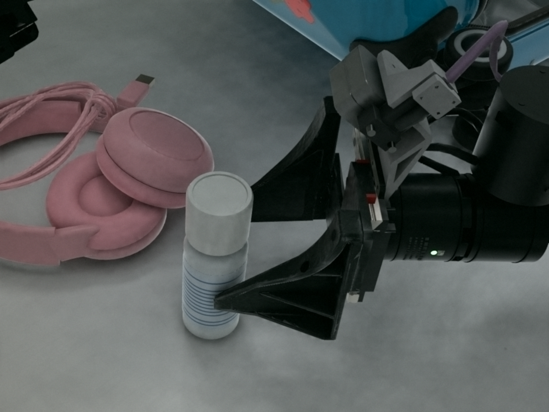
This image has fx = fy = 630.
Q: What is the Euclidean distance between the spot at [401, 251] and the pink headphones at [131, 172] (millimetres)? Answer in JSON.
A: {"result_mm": 202}
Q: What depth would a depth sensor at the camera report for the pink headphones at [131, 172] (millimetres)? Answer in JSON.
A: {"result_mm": 458}
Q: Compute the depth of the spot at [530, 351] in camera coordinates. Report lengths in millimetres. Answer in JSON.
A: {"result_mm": 476}
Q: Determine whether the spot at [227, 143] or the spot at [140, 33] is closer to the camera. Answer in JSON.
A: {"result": "spot at [227, 143]"}
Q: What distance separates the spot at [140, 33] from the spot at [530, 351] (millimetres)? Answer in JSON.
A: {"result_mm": 526}
